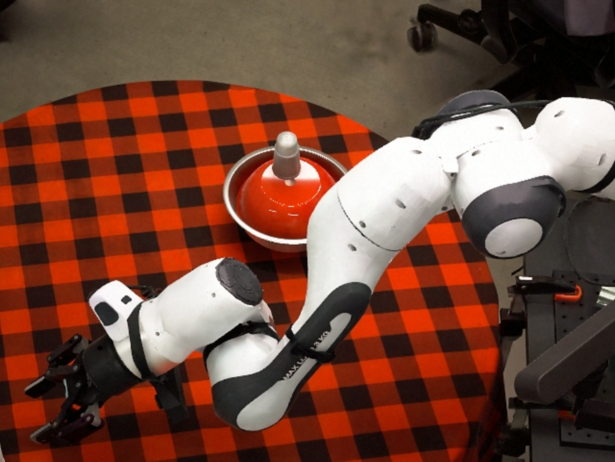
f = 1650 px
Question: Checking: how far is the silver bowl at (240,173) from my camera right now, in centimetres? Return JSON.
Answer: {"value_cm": 247}

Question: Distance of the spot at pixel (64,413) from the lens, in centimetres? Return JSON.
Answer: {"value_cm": 206}

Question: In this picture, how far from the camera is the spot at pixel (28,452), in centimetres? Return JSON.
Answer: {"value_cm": 220}

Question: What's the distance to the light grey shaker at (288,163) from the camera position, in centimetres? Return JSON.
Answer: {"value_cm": 239}

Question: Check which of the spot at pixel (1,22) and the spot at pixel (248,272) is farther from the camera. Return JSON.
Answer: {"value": "spot at pixel (1,22)"}

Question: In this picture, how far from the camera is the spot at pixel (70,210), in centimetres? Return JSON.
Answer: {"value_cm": 248}

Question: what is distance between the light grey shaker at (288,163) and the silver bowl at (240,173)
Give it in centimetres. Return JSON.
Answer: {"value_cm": 11}

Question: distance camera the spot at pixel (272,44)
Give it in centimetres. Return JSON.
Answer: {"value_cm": 385}

